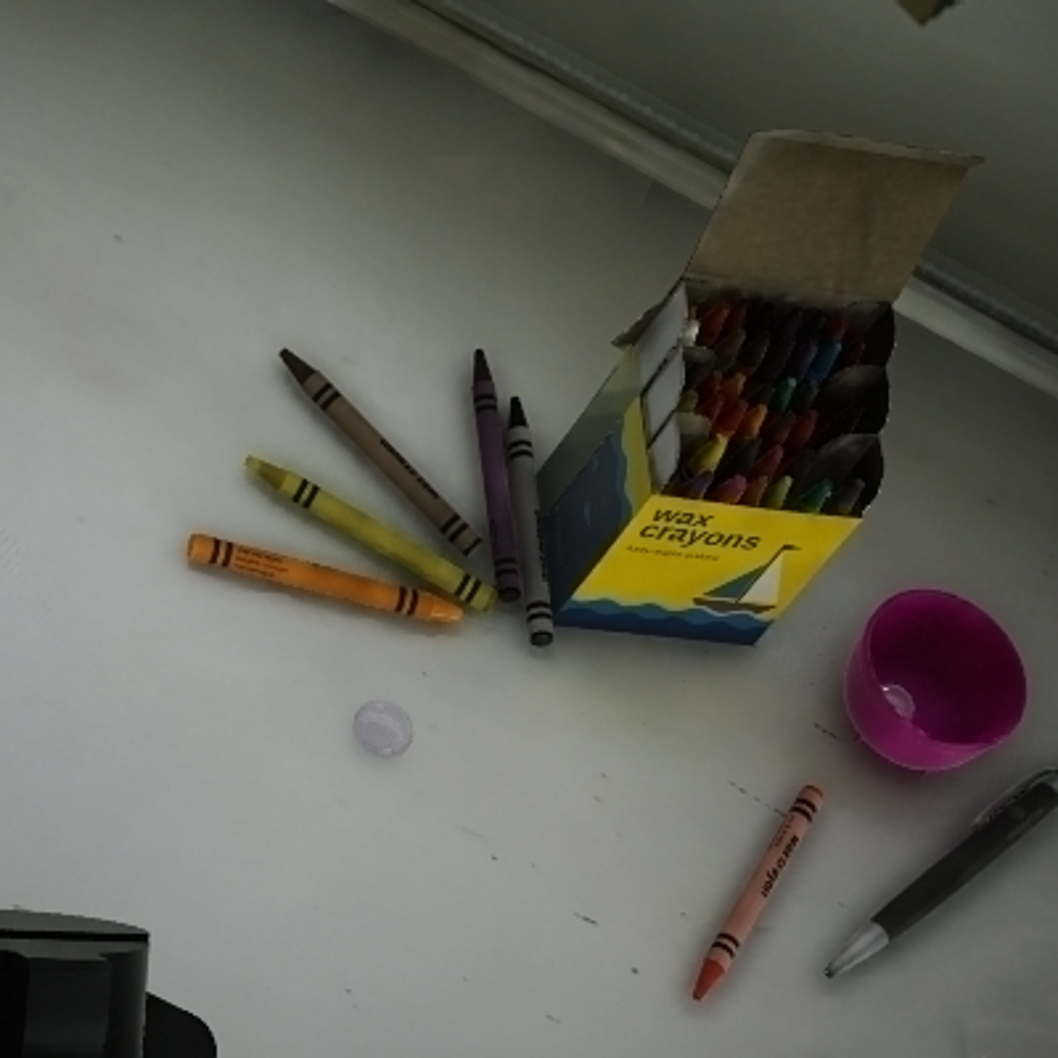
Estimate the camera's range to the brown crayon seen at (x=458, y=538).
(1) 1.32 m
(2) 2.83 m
(1) 1.32 m
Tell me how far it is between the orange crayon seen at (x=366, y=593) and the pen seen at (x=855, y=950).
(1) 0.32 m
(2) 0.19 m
(2) 0.19 m
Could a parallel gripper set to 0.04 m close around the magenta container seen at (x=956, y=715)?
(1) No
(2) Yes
(1) No
